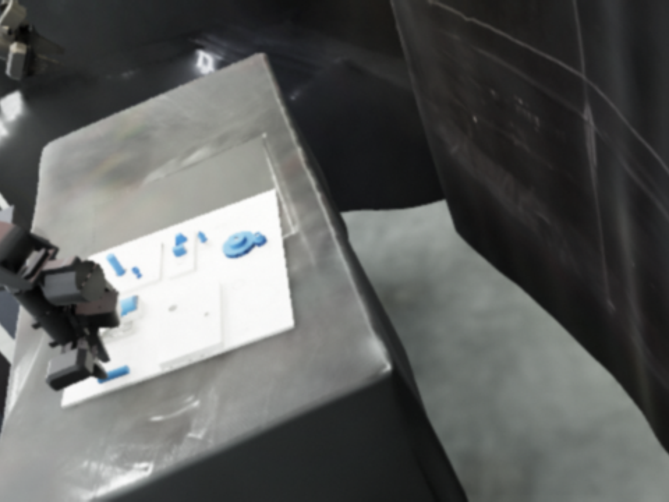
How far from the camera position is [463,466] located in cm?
180.3

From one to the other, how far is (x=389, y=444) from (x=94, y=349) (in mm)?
450

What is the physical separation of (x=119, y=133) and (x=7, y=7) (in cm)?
44.5

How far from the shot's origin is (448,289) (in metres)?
2.250

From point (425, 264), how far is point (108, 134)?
972mm

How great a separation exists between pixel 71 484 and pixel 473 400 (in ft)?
3.528

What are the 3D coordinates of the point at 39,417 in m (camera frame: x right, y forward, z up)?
(-0.457, 1.248, -0.258)

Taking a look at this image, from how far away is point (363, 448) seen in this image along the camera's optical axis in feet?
3.733

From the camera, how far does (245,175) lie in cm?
159.6

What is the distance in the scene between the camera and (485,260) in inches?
90.11

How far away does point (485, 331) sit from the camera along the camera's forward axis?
6.842 ft

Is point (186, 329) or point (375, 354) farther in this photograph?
point (186, 329)

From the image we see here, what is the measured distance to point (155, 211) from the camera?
160.6 cm

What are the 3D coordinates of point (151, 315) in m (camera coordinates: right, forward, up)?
(-0.306, 1.340, -0.108)

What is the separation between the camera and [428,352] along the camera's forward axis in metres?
2.098

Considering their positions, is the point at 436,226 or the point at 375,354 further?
the point at 436,226

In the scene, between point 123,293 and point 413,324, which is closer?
point 123,293
